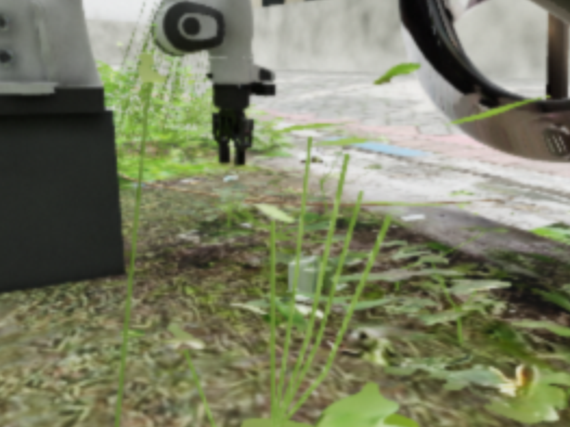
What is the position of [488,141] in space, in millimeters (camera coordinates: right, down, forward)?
(313, -110, 778)

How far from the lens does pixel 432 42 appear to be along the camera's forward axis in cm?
84.4

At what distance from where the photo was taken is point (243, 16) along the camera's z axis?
0.953 meters

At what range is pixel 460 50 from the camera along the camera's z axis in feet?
2.721

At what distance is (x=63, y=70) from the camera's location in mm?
508

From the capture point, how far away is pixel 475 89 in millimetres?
793

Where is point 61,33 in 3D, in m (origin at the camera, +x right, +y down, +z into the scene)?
(-0.221, -0.178, 0.506)

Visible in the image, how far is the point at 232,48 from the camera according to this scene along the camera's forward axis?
963 millimetres

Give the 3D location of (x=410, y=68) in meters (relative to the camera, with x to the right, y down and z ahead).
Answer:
(0.043, -0.050, 0.174)

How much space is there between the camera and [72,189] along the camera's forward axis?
0.538 m

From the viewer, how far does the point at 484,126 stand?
772mm

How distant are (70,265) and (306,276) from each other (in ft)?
0.850

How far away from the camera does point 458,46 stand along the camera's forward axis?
2.732ft
